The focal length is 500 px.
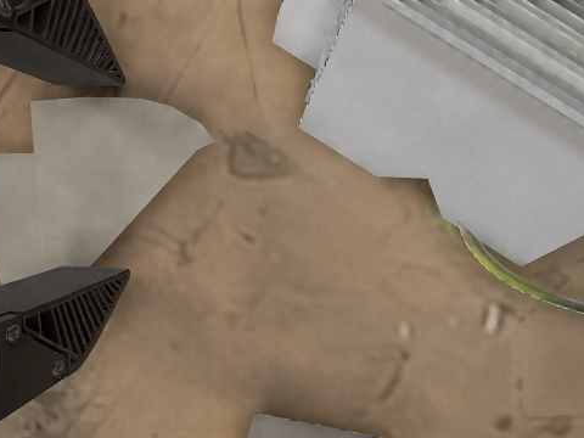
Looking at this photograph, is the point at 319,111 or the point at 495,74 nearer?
the point at 495,74

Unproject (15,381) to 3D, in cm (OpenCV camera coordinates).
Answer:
(-6.9, 4.0, 12.5)

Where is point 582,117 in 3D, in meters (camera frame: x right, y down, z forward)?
(0.073, -0.025, 0.126)

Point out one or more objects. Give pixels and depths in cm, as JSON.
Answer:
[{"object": "pale grey card", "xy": [79, 195], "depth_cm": 19.0}, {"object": "thin curved strand", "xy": [504, 271], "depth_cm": 17.8}]

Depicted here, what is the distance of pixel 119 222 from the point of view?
0.621ft

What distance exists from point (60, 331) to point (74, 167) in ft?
0.23

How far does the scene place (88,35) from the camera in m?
0.16

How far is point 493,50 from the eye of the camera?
12.5 cm

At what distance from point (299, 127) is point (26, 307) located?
0.340ft

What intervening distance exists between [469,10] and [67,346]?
0.14m

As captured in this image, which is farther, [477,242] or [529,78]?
[477,242]

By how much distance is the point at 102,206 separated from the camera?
0.621 ft

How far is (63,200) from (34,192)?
12 millimetres

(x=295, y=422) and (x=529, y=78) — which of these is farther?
(x=295, y=422)

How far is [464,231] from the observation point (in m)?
0.18

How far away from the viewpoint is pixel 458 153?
0.15 metres

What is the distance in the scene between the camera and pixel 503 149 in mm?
143

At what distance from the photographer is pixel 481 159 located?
15.0 centimetres
